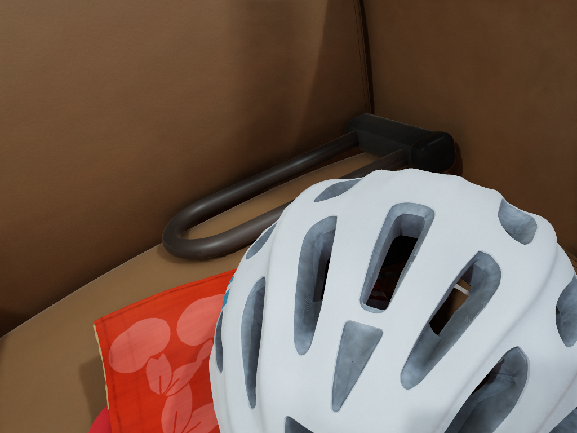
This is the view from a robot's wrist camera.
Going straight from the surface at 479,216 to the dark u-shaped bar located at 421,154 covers 23.1 centimetres.
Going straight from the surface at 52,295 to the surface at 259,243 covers 34.6 centimetres.
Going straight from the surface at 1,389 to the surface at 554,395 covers 42.6 centimetres.
